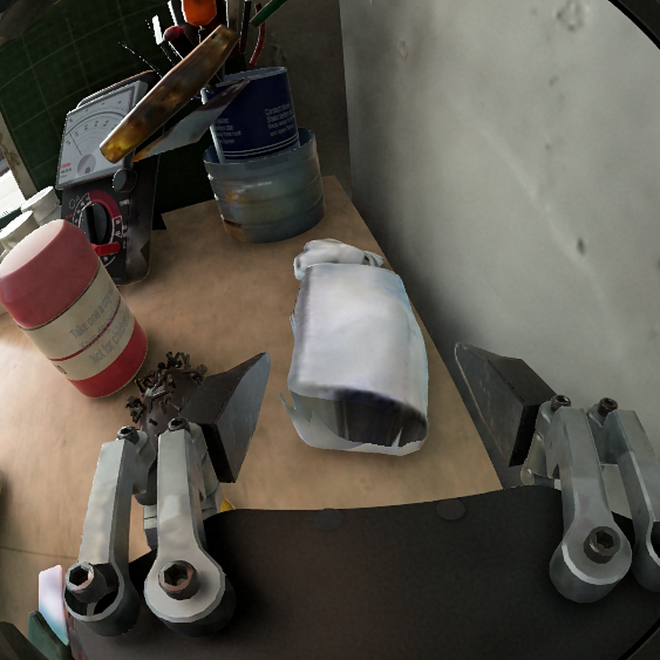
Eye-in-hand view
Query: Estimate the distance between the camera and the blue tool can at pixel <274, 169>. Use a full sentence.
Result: The range from the camera to the blue tool can at pixel <274, 169> is 226 mm.
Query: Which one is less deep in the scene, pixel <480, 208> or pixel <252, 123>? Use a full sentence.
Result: In this photo, of pixel <480, 208> and pixel <252, 123>, the one closer to the camera is pixel <480, 208>.
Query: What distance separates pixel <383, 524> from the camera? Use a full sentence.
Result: In this image, the depth of pixel <383, 524> is roughly 46 mm.
